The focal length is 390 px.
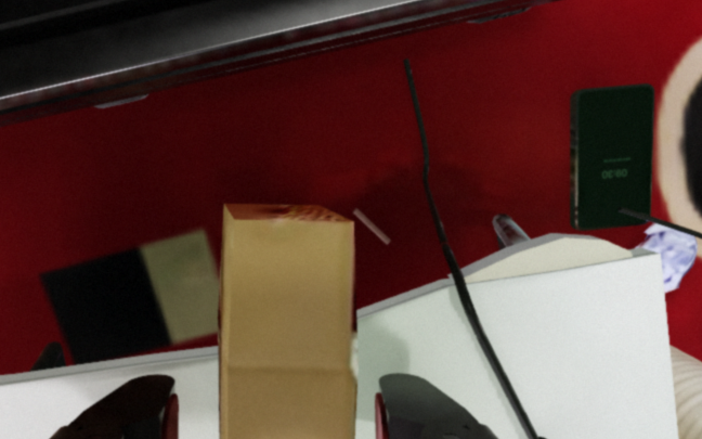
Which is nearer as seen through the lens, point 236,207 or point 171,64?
point 171,64

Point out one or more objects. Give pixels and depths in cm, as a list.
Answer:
- long brown cardboard container (309, 331): 17.2 cm
- phone (596, 173): 45.5 cm

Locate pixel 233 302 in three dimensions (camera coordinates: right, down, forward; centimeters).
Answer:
(-5.3, 3.5, 16.3)

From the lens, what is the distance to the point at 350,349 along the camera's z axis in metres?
0.176

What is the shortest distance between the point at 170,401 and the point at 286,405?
0.054 meters

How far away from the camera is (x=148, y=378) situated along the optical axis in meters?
0.191

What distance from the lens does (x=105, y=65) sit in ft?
0.398

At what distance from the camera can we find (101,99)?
0.512 feet

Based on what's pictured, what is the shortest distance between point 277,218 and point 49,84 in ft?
0.322

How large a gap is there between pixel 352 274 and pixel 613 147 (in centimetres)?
39.6

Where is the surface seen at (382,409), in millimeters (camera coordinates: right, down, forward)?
(10, 83, 182)

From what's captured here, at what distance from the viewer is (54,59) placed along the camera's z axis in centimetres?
11.8

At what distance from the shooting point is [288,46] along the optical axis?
154mm

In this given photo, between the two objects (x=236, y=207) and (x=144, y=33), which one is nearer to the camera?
(x=144, y=33)

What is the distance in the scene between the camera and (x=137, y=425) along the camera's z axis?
150 mm

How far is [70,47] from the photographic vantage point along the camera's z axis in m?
0.118

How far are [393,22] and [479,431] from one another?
0.531ft
